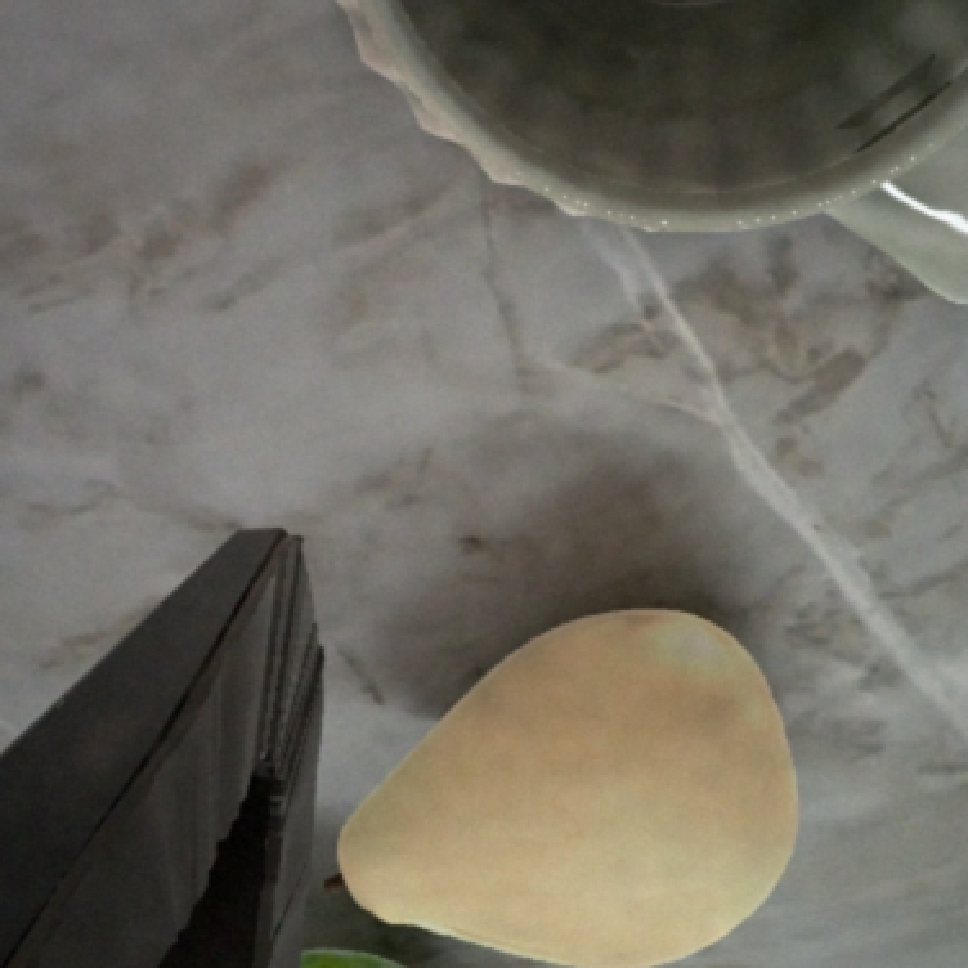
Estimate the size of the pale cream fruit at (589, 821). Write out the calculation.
Physical size ≈ 7.5 cm
Endpoints: (470, 941), (752, 659)
Size in pixels = sqrt((752 - 470)^2 + (941 - 659)^2) = 399 px
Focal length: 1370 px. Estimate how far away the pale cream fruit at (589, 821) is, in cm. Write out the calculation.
Distance = focal length * physical size / size in pixels = 1370 * 7.5 / 399 = 25.8 cm
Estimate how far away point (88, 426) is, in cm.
26.0
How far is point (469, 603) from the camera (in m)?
0.282
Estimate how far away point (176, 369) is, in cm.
25.4
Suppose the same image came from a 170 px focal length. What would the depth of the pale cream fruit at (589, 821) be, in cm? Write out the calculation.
Distance = focal length * physical size / size in pixels = 170 * 7.5 / 399 = 3.2 cm
